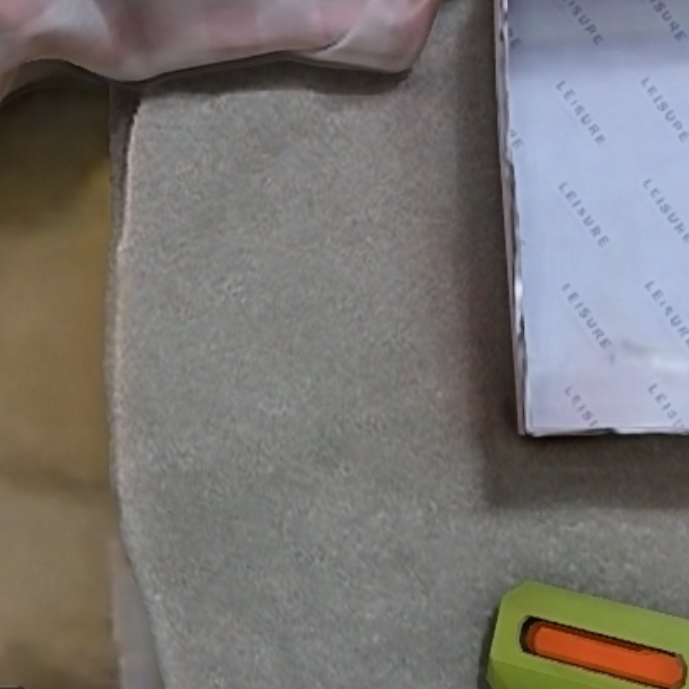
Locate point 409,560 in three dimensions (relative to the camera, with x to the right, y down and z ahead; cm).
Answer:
(2.1, 7.0, 29.0)

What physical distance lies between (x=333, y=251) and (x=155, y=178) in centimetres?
6.8

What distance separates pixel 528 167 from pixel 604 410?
85 millimetres

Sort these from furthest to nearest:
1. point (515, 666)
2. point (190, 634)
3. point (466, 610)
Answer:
point (190, 634), point (466, 610), point (515, 666)

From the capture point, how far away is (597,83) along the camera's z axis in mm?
294

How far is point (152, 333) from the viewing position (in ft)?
1.01

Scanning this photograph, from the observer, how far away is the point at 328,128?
322mm

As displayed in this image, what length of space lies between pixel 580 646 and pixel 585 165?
0.500 feet

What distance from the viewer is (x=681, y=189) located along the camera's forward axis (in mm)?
289

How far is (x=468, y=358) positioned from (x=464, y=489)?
4.3cm

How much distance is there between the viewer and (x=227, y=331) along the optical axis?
308 millimetres

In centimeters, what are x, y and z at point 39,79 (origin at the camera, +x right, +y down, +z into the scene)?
(-10.9, -9.5, 33.1)

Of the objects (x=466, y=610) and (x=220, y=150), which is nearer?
(x=466, y=610)

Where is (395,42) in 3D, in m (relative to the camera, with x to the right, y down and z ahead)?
(0.017, -0.100, 0.299)

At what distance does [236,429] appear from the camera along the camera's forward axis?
12.00 inches

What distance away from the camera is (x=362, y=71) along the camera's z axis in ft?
1.04

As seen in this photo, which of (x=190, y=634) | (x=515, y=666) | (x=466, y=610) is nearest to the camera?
(x=515, y=666)

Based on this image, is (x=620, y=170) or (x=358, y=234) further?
(x=358, y=234)

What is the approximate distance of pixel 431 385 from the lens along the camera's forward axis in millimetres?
298

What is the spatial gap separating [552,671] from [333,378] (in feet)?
0.38

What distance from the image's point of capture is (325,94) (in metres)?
0.32

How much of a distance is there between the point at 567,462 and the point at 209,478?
11.9cm

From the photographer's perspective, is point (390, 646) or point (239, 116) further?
point (239, 116)
